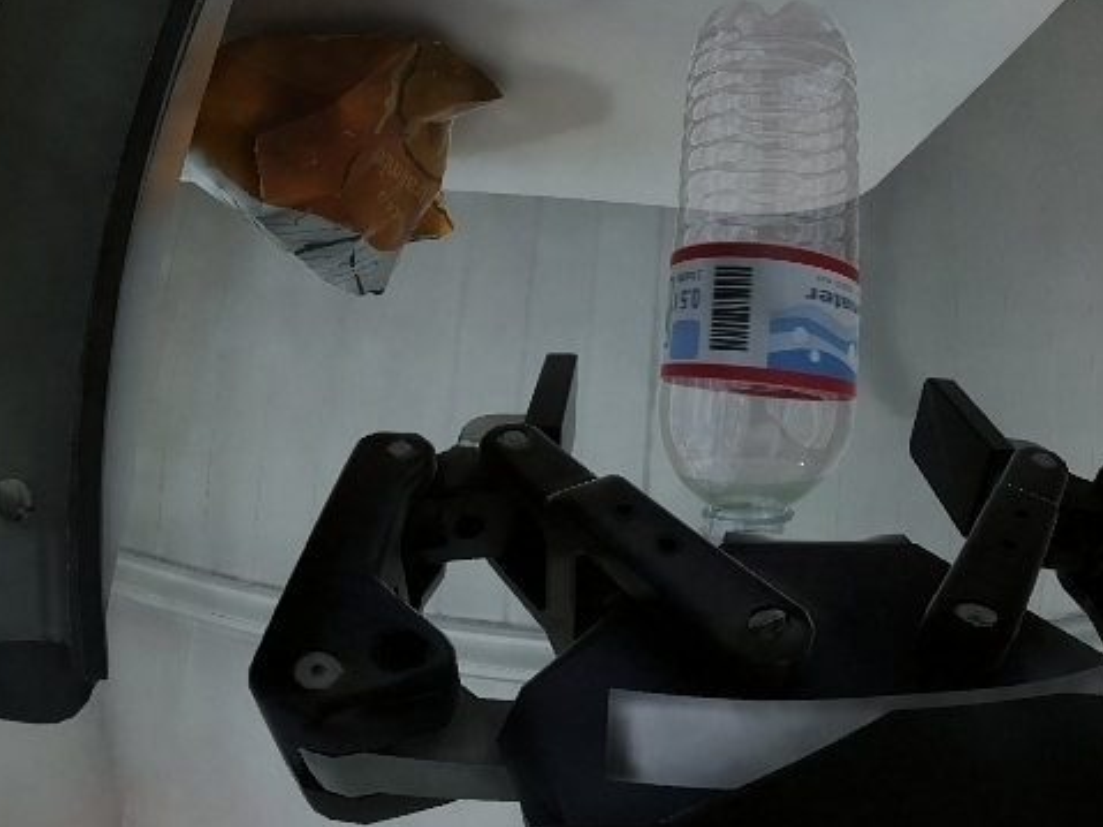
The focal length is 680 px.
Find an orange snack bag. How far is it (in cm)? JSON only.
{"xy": [300, 150], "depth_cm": 24.5}
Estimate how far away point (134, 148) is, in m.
0.063
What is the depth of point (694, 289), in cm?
20.3
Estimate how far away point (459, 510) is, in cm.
10.7
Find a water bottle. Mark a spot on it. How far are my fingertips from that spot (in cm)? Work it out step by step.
Where the fingertips would meet: pixel (748, 384), depth: about 17.0 cm
Water bottle: pixel (740, 270), depth: about 19.6 cm
Ahead = object depth - fingertip depth = 19.6 - 17.0 = 2.6 cm
Right of the fingertips: about 0.2 cm
Down from the fingertips: about -3.0 cm
Distance = sqrt(ahead^2 + right^2 + down^2) = sqrt(2.6^2 + 0.2^2 + (-3.0)^2) = 4.0 cm
